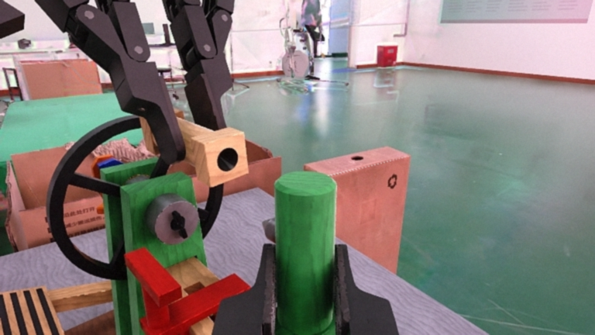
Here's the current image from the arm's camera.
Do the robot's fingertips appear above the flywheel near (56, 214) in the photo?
no

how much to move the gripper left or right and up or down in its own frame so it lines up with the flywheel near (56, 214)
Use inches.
left by 5.6 inches / down by 1.0 inches

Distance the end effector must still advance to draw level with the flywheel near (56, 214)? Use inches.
approximately 2.5 inches

